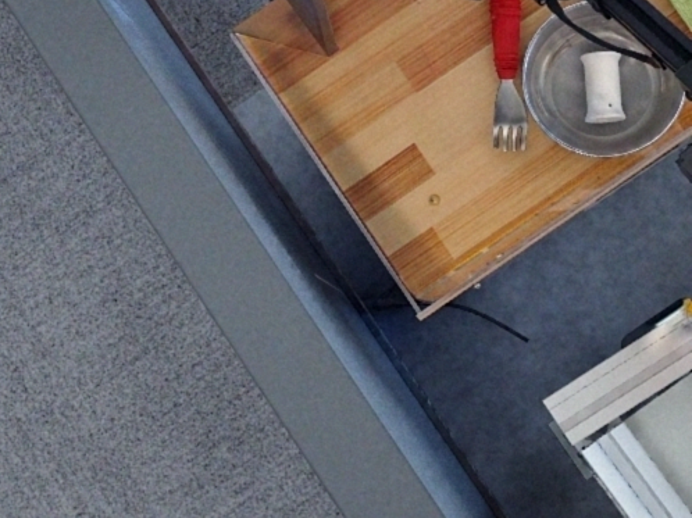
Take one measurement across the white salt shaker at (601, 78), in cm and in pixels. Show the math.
True span ≈ 5.3 cm
Opposite edges: (600, 51), (605, 122)
Span in the image = sqrt((605 - 600)^2 + (122 - 51)^2) = 71 px
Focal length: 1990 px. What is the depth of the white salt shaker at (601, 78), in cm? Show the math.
Distance from the camera = focal length * true span / span in the image = 1990 * 5.3 / 71 = 148.5 cm
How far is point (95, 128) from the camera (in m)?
1.374
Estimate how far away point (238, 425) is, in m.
2.103
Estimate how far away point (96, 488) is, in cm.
212.0
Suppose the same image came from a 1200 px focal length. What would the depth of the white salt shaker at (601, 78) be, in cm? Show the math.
Distance from the camera = focal length * true span / span in the image = 1200 * 5.3 / 71 = 89.6 cm
